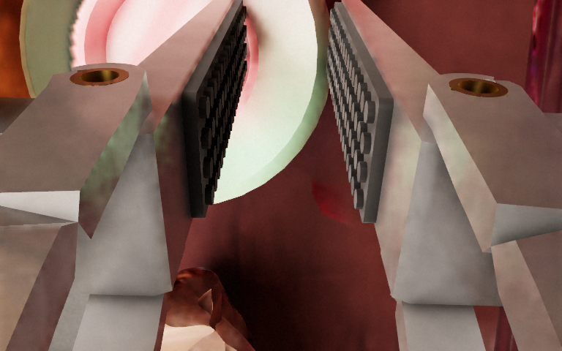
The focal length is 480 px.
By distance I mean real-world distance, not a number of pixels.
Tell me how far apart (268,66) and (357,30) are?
3.9 centimetres

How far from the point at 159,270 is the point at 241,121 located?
0.265 ft

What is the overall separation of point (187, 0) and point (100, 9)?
0.078 ft

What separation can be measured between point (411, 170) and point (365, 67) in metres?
0.027

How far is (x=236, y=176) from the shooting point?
0.452ft

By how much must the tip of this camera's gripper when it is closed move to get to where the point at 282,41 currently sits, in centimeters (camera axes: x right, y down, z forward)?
(-0.1, 0.0, 0.0)

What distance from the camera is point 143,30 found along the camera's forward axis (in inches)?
5.37

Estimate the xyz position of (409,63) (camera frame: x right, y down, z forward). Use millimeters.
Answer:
(20, -17, 74)

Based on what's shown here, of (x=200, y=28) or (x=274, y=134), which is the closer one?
(x=200, y=28)

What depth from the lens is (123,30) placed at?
0.137 metres

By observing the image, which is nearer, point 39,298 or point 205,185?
point 39,298

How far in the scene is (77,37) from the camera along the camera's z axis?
129mm

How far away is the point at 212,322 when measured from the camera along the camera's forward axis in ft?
0.690

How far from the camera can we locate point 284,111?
13.3 cm

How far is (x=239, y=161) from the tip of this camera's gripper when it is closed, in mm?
36

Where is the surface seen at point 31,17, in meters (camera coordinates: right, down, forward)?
(-0.067, -0.043, 0.128)

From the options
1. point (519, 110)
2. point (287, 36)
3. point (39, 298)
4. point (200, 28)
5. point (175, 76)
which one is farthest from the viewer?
point (287, 36)

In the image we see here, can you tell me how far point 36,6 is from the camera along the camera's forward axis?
128mm

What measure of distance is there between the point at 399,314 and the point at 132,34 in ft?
0.367

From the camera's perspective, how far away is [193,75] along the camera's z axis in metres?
0.069

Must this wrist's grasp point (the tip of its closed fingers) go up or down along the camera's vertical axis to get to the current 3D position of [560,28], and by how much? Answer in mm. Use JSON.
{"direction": "up", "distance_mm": 34}

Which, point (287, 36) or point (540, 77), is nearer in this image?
point (287, 36)

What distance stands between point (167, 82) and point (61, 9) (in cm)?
8.4

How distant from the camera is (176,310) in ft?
0.705

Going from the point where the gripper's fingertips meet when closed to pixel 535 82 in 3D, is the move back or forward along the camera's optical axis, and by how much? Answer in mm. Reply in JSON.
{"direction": "forward", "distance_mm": 124}

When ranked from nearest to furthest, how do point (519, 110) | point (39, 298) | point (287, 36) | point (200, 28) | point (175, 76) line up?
1. point (39, 298)
2. point (519, 110)
3. point (175, 76)
4. point (200, 28)
5. point (287, 36)

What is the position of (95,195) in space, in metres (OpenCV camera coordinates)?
(-0.013, 0.001, 0.034)
